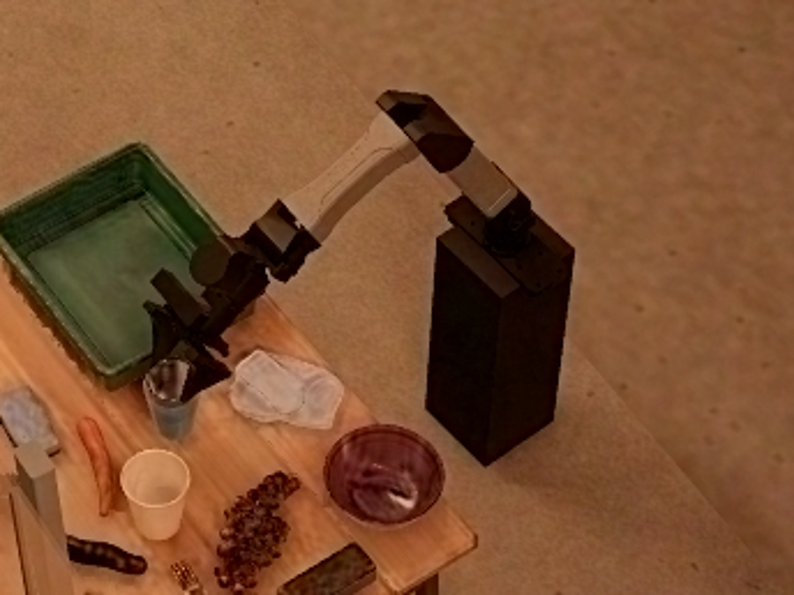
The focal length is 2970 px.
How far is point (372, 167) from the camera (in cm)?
386.8
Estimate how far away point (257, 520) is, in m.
3.950
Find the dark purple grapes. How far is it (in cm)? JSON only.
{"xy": [257, 506], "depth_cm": 396.4}
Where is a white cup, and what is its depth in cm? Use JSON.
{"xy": [151, 494], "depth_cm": 399.2}
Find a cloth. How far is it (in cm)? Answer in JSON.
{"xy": [268, 386], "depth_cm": 411.3}
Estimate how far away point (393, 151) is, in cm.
386.3
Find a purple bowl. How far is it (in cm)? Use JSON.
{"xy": [365, 476], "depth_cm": 401.4}
